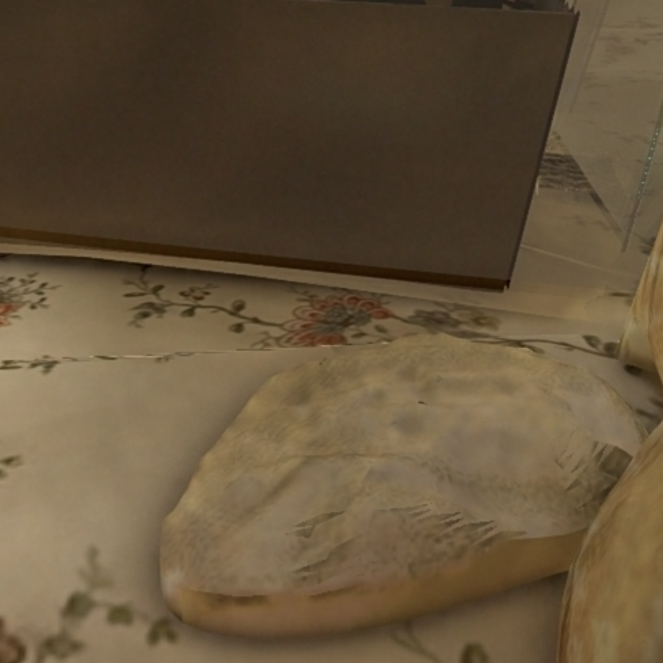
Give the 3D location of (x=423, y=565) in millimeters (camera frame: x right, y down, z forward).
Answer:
(18, 47, 166)

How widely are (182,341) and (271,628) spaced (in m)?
0.121

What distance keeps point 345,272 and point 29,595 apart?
0.566 ft

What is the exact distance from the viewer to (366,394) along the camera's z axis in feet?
0.640

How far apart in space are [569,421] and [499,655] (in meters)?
0.054

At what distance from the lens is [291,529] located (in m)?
0.163

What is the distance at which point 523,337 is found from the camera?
0.269 metres

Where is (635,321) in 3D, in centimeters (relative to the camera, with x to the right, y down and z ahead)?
(8.6, -0.3, 24.3)

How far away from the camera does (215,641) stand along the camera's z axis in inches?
6.31

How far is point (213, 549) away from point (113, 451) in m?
0.052

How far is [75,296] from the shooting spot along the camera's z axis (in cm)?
28.7

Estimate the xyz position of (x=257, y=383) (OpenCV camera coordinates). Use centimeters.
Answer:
(-2.0, 1.4, 22.6)

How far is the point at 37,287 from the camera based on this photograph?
0.292m

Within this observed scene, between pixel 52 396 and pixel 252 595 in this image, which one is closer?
pixel 252 595

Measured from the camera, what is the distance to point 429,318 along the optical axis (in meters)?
0.288

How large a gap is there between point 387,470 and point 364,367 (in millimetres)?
41

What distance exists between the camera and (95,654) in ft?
0.508

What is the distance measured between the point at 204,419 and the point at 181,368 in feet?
0.073

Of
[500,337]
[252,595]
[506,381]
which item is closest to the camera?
[252,595]

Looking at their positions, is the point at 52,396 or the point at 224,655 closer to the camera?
the point at 224,655

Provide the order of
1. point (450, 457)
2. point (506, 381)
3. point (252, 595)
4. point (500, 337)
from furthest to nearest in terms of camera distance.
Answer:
point (500, 337) → point (506, 381) → point (450, 457) → point (252, 595)

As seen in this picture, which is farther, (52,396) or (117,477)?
(52,396)

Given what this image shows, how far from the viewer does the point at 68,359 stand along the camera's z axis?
9.26 inches
